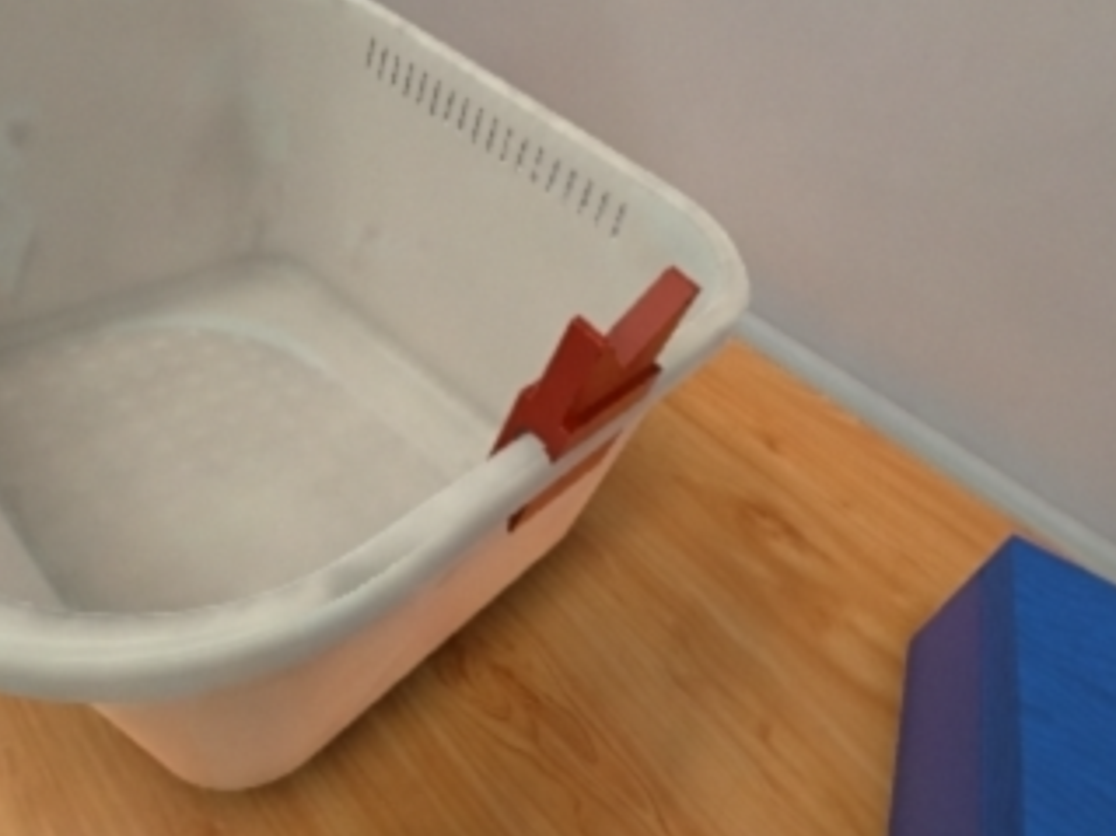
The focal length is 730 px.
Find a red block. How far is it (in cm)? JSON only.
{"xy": [592, 362], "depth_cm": 15.9}
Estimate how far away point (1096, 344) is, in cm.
44.0
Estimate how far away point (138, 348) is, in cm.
39.4
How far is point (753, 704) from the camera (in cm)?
31.9
